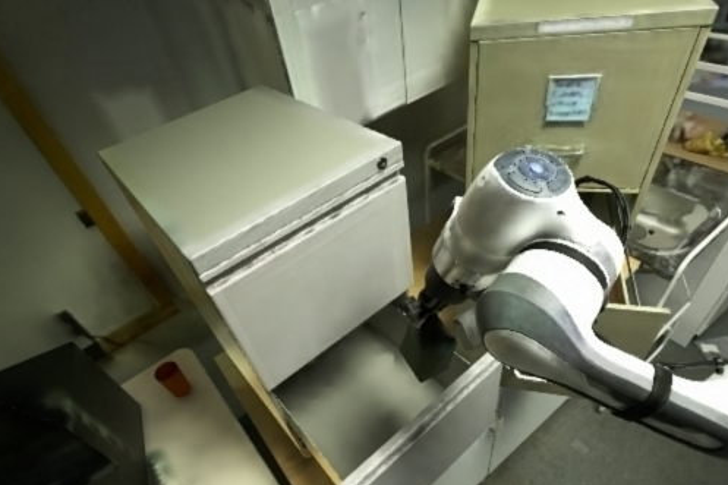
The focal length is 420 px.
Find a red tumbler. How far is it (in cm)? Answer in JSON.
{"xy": [175, 383], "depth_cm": 137.6}
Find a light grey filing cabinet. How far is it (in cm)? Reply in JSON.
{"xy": [258, 248], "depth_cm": 60.3}
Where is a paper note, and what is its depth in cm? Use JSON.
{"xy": [561, 103], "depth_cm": 80.5}
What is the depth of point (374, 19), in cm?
109.5
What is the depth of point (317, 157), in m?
0.68
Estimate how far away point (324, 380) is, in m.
1.12
